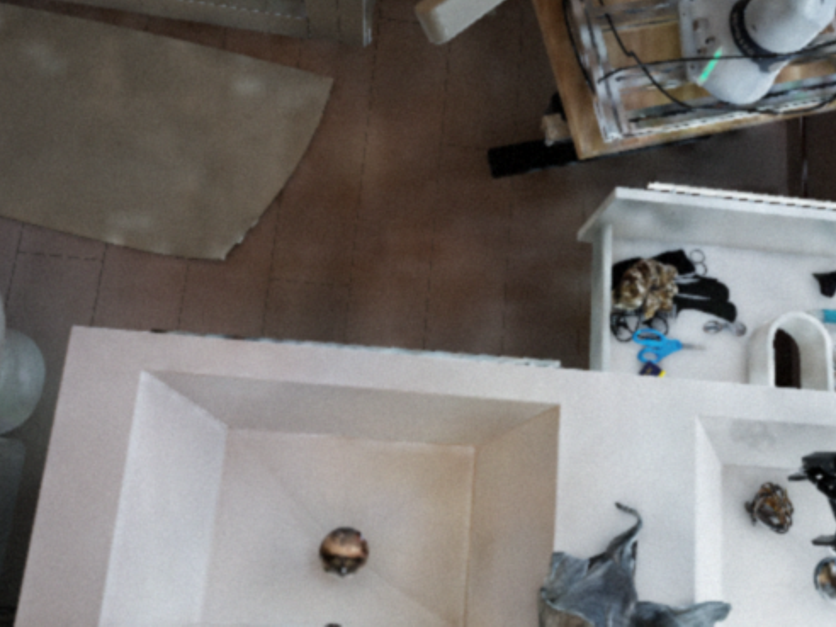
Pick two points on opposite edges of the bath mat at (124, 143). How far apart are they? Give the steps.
Real size ~ 56.0 cm
Opposite edges: (101, 240), (150, 34)
Size in pixels = sqrt((150 - 101)**2 + (240 - 34)**2) = 212 px
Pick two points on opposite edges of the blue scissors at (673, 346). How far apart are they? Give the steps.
Real size ~ 11.1 cm
Opposite edges: (645, 346), (705, 346)
Size in pixels = 705 - 645 = 60 px
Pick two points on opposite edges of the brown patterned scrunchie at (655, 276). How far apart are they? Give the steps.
Real size ~ 10.1 cm
Opposite edges: (620, 280), (672, 296)
Size in pixels = sqrt((672 - 620)**2 + (296 - 280)**2) = 54 px
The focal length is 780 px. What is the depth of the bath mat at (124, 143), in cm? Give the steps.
Depth = focal length * real size / size in pixels = 780 * 56.0 / 212 = 206.0 cm
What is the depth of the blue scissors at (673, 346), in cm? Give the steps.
Depth = focal length * real size / size in pixels = 780 * 11.1 / 60 = 144.3 cm
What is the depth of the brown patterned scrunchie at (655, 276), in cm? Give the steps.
Depth = focal length * real size / size in pixels = 780 * 10.1 / 54 = 145.9 cm
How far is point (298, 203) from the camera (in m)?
2.001
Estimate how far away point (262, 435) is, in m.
1.133
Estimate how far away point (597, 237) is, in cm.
139.2
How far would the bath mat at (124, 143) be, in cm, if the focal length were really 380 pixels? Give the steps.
Depth = focal length * real size / size in pixels = 380 * 56.0 / 212 = 100.4 cm
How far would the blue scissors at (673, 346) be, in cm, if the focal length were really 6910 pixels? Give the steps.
Depth = focal length * real size / size in pixels = 6910 * 11.1 / 60 = 1278.3 cm
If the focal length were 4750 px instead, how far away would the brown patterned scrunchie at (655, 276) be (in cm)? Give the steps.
Depth = focal length * real size / size in pixels = 4750 * 10.1 / 54 = 888.4 cm
